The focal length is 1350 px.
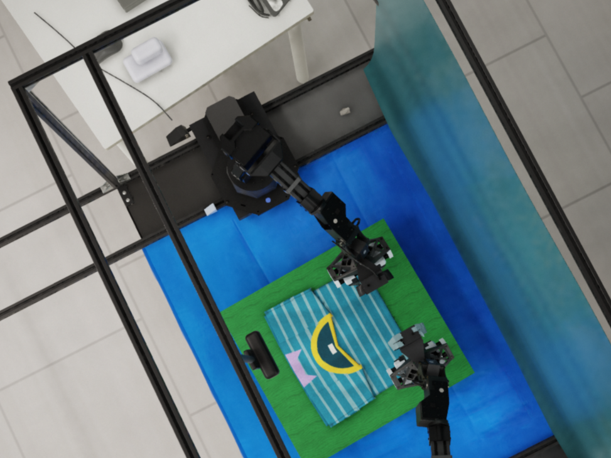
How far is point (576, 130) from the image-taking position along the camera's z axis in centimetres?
413.7

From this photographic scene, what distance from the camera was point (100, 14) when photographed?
350.3 centimetres

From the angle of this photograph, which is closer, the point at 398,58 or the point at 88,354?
the point at 398,58

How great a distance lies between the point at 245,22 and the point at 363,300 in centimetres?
79.8

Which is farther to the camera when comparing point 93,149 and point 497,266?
point 93,149

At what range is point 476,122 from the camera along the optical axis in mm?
2487

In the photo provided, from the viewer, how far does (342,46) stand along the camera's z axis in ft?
13.797

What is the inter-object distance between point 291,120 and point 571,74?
114.4 cm

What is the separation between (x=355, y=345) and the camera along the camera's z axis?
3.237 meters

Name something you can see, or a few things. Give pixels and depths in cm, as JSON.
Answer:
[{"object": "white rounded block", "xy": [142, 56], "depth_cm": 340.6}]

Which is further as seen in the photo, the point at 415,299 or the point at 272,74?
the point at 272,74

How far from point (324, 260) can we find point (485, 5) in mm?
1313

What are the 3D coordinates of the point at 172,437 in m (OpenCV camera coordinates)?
(-0.398, 0.625, 4.053)

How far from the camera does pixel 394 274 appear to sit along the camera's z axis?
3262 millimetres

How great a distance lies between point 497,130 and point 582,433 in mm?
1316

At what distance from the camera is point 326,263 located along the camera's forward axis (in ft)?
10.739

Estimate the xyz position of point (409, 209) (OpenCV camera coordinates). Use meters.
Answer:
(0.260, -0.048, 3.380)

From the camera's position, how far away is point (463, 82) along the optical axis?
2434 mm
